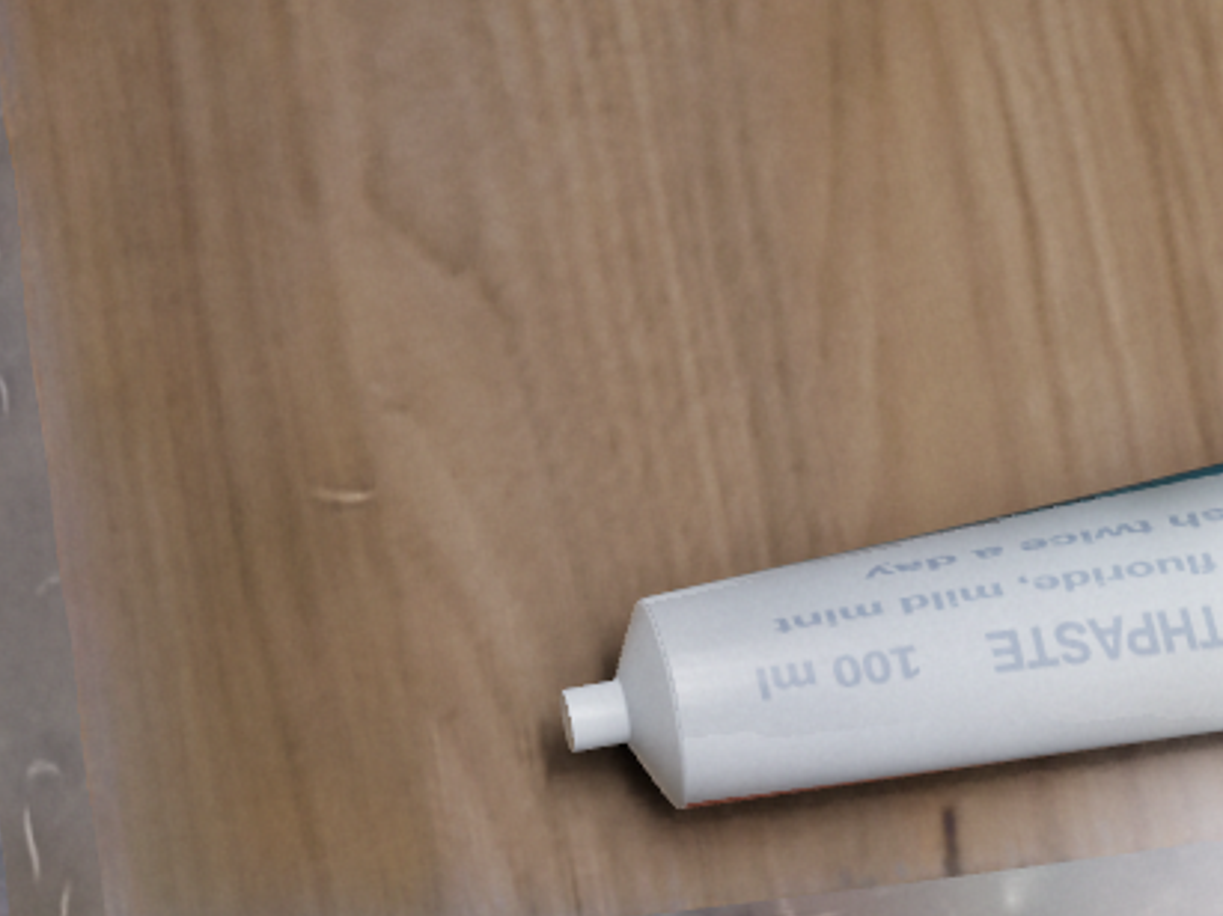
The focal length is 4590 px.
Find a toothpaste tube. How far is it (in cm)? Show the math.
Pixel: (1034, 596)
Endpoints: (1012, 511), (1060, 752)
Size in the image = √((1060 - 1012)² + (752 - 511)²) = 246 px
Physical size ≈ 4.5 cm
Distance = focal length × physical size / size in the image = 4590 × 4.5 / 246 = 84.0 cm
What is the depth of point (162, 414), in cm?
84.5
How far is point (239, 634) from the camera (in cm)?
82.6
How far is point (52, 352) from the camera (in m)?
0.85
